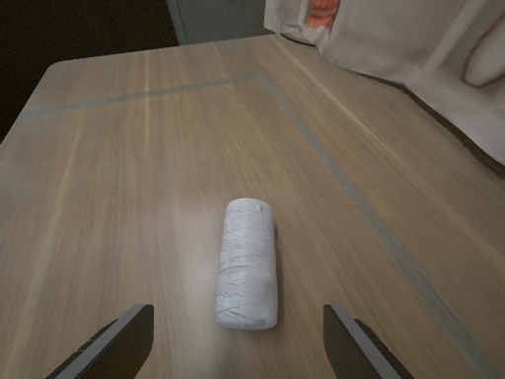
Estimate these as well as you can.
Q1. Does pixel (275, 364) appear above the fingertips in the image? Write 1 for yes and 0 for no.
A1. 0.

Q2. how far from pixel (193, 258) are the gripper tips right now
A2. Around 114 millimetres to pixel (193, 258).

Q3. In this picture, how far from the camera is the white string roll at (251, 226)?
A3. Approximately 146 millimetres.

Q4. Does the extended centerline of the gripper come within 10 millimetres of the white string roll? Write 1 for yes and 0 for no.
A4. 0

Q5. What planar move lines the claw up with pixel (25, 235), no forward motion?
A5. Adjust 248 millimetres to the left and 13 millimetres up.

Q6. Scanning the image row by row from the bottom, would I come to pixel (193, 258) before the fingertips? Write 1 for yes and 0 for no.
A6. 0.

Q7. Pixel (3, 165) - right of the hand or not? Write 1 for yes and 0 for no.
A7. 0

